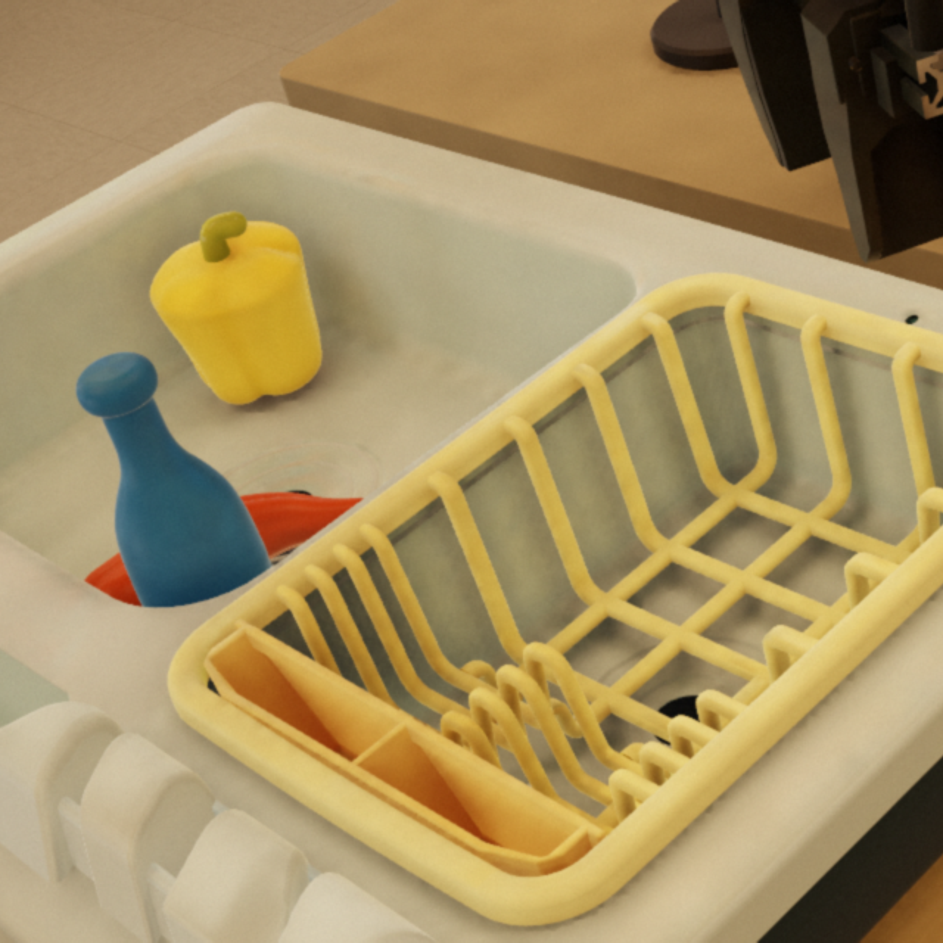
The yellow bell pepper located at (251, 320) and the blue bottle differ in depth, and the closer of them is the blue bottle.
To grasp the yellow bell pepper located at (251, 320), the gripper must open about 45 mm.
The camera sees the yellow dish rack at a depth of 370 mm.
